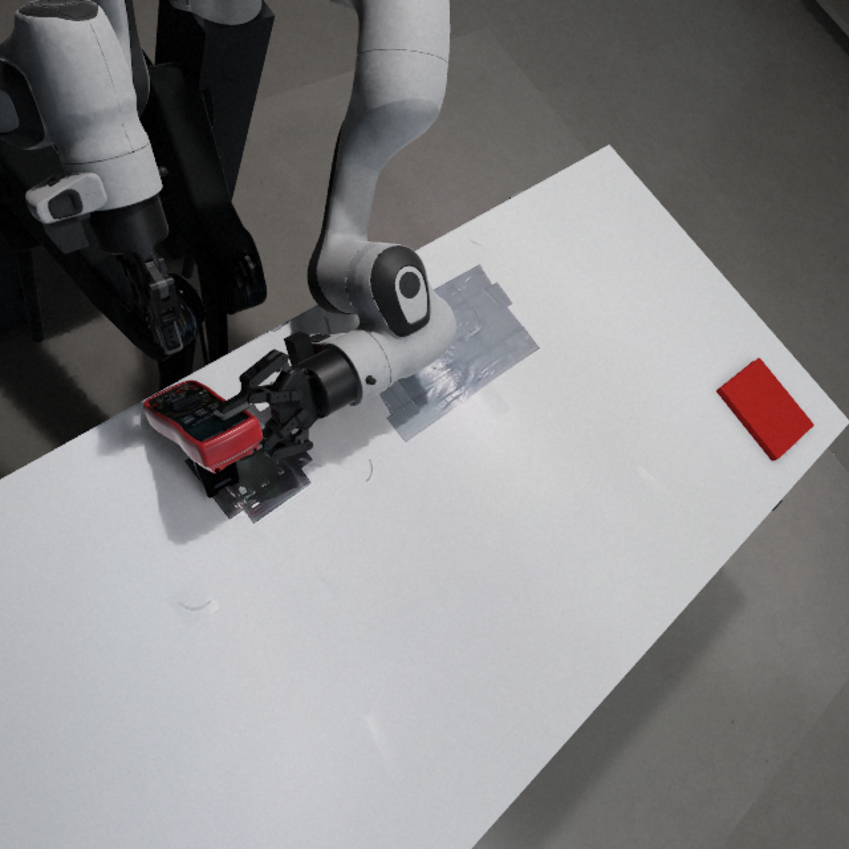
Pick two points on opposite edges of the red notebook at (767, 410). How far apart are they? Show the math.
Actual size ≈ 15.0 cm
Endpoints: (737, 373), (794, 444)
Size in pixels = √((794 - 737)² + (444 - 373)²) = 91 px
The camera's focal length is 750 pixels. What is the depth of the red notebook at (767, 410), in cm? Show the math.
Depth = focal length · actual size / size in pixels = 750 · 15.0 / 91 = 123.6 cm
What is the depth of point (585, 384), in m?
1.203
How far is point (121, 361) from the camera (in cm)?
169.2
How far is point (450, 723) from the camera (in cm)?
93.4
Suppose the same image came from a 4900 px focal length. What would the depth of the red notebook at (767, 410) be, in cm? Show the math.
Depth = focal length · actual size / size in pixels = 4900 · 15.0 / 91 = 807.7 cm
